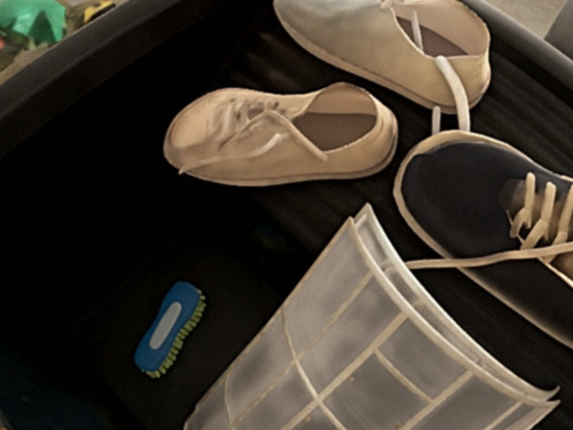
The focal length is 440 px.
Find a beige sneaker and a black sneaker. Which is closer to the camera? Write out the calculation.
Beige sneaker: at (289, 129), depth ≈ 31.7 cm
Black sneaker: at (528, 250), depth ≈ 24.8 cm
Comparison: 24.8 < 31.7
Closer: black sneaker
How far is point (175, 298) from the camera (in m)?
0.470
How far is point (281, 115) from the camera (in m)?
0.333
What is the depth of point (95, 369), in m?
0.456
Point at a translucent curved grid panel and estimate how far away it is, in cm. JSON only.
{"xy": [350, 364], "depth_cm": 27.5}
